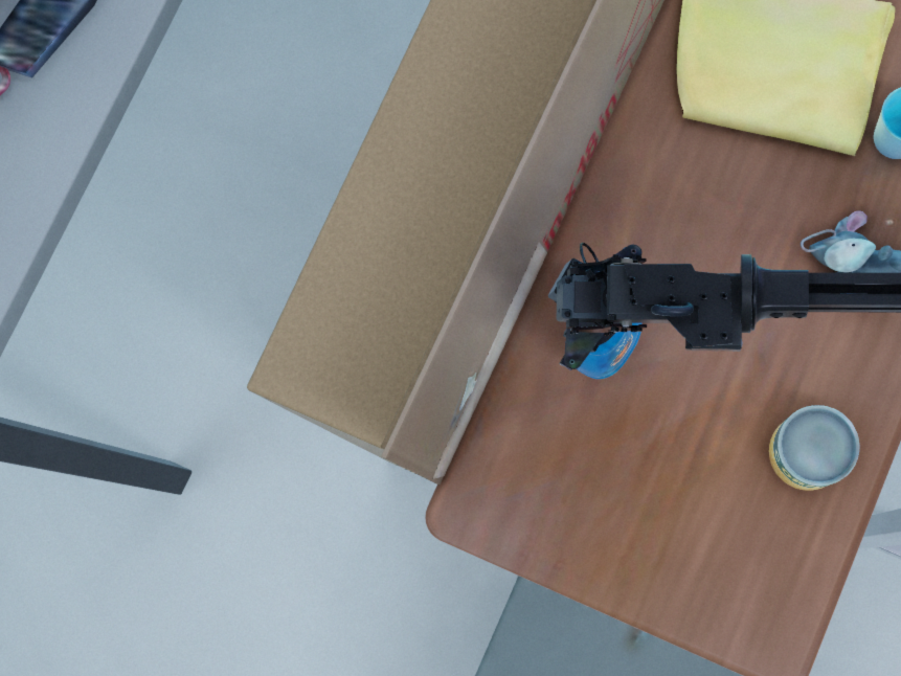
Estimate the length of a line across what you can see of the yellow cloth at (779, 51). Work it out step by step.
True size ≈ 18.2 cm
Opposite edges: (679, 29), (877, 74)
Size in pixels = √((877 - 679)² + (74 - 29)²) = 203 px
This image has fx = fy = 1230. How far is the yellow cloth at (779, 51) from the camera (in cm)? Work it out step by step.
Distance from the camera = focal length · true size / size in pixels = 1230 · 18.2 / 203 = 110.3 cm
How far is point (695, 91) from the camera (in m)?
1.11
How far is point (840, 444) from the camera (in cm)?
100.6
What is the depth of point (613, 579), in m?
1.05
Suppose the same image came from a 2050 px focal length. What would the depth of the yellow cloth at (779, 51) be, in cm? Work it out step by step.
Distance from the camera = focal length · true size / size in pixels = 2050 · 18.2 / 203 = 183.8 cm
